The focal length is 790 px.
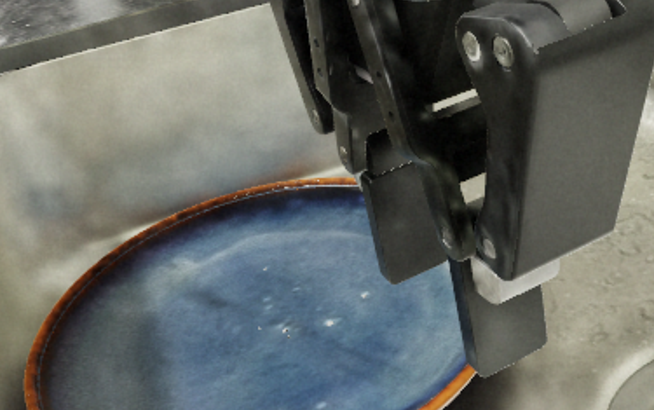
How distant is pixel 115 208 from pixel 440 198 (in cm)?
31.1

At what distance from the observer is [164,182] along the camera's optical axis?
1.476 feet

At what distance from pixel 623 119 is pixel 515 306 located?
7.0 cm

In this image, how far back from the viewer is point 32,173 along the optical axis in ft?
1.391

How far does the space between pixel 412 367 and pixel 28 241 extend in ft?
0.728

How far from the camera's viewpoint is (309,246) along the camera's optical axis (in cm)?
42.3

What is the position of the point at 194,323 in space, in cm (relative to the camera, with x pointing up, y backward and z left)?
(-5.6, -38.5, 6.2)

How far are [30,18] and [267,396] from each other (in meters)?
0.255

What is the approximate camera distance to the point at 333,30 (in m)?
0.189

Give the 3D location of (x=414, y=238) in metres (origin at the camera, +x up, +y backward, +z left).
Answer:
(-0.010, -0.237, -0.027)

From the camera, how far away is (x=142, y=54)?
1.379 feet

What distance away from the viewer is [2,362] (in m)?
0.367

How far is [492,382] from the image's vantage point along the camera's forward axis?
0.327 metres

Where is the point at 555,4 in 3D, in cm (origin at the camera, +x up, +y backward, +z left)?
(3.2, -12.2, -3.7)

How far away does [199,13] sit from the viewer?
41.7cm

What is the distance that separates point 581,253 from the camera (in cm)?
39.0

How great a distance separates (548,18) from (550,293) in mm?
270
